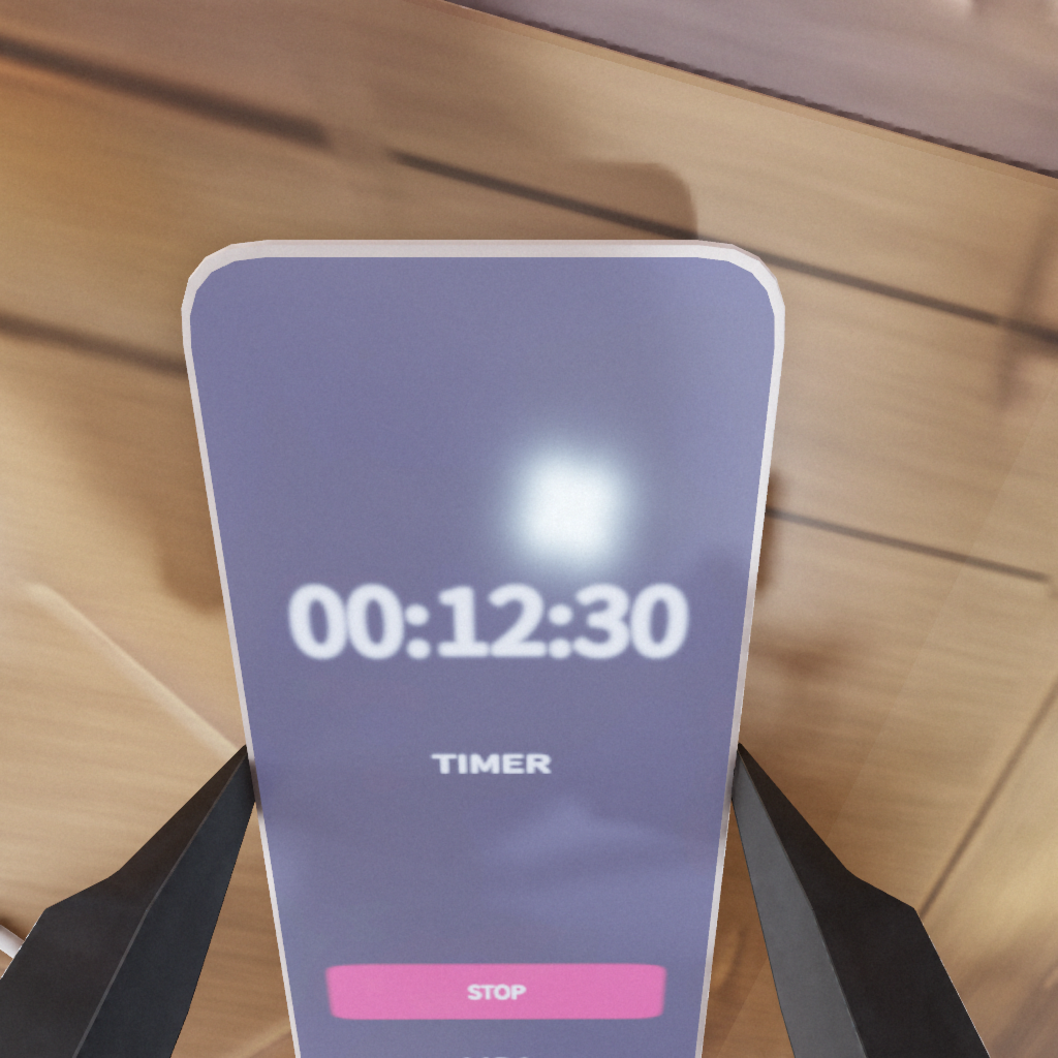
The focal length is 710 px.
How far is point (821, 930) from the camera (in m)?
0.079
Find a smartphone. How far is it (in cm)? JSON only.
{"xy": [488, 500], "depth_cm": 9.4}
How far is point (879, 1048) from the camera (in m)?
0.069
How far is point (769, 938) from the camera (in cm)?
9.5
